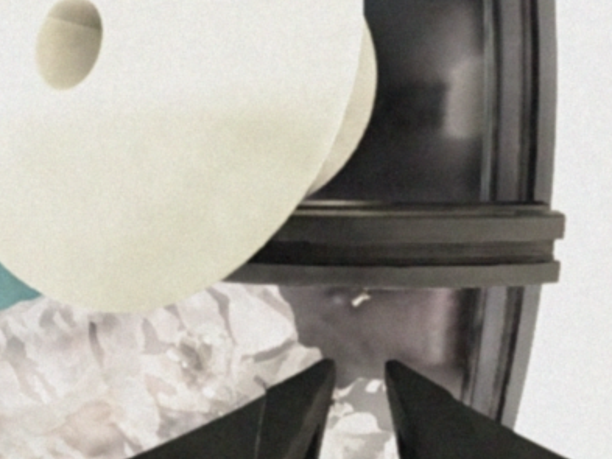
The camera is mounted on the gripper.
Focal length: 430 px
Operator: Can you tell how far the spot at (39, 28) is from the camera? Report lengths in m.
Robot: Maybe 0.064 metres.
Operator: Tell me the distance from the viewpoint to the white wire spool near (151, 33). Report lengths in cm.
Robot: It's about 6.0 centimetres away.
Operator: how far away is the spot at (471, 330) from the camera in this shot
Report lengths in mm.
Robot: The spot at (471, 330) sits about 148 millimetres away.
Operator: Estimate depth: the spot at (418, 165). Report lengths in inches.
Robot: 5.6 inches from the camera.
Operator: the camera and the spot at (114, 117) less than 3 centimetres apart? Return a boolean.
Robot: false
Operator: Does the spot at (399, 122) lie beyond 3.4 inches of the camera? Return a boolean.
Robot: true
